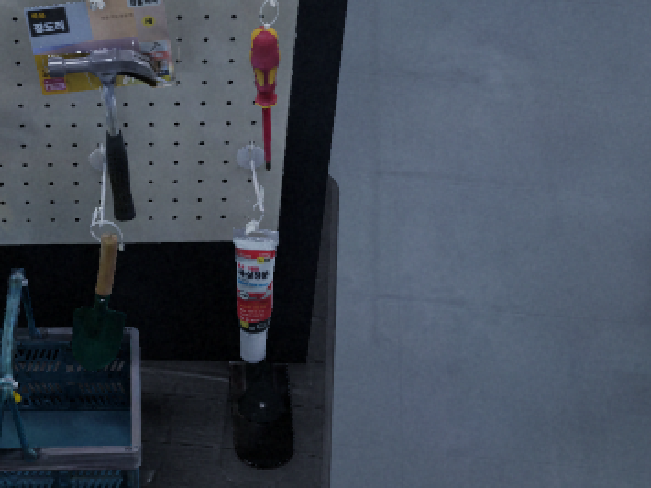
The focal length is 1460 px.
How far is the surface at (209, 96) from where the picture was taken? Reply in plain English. Its depth is about 1.62 meters.
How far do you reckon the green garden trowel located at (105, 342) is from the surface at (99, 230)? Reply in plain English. 0.13 meters or so.
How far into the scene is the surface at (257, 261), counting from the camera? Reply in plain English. Estimated at 1.67 meters.
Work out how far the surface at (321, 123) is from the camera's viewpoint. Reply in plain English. 1.72 meters from the camera.
